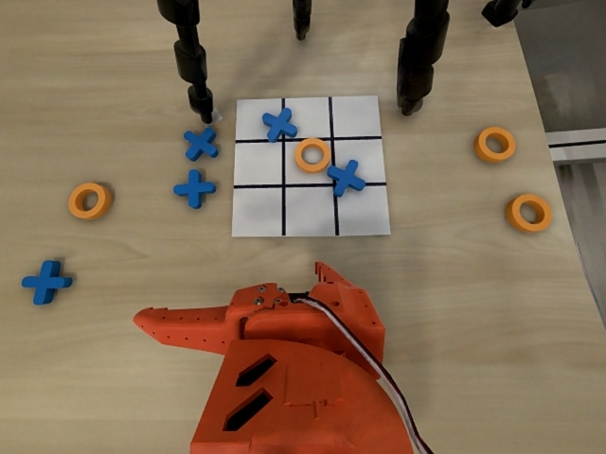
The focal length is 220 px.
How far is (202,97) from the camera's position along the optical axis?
23.0cm

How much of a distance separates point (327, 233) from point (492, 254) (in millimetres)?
185

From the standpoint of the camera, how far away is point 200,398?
0.220m

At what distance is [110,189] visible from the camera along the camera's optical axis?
10.45 inches

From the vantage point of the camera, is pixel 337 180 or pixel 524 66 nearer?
pixel 337 180

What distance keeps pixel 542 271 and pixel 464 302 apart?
93 mm

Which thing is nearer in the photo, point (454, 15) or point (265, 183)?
point (265, 183)

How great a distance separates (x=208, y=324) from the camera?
0.112 meters

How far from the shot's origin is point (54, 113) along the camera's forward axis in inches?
11.31

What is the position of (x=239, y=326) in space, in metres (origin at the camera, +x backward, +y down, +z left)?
(-0.110, 0.050, 0.032)

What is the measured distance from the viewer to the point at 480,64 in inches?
11.46

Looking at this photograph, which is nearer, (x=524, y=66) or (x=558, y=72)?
(x=524, y=66)

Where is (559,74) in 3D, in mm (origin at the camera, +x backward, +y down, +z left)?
(-1141, -796, -1333)

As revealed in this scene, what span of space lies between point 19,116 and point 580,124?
76.84 inches

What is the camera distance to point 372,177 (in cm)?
26.0

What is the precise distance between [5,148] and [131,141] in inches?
6.34

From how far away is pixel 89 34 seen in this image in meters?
0.311
